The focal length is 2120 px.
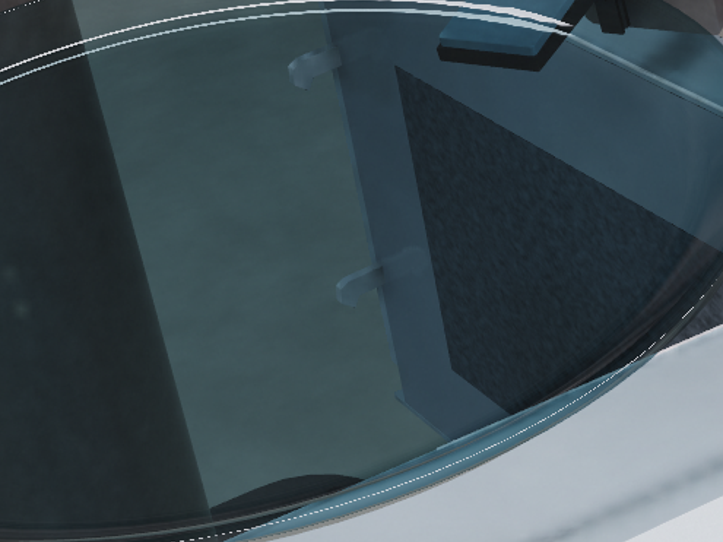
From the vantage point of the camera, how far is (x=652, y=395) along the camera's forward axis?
0.504m

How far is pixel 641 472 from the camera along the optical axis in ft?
1.573

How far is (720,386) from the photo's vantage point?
50.2cm

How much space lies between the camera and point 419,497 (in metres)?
0.486

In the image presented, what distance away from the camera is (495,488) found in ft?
1.587

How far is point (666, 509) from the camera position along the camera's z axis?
465 millimetres

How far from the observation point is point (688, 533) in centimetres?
45.7
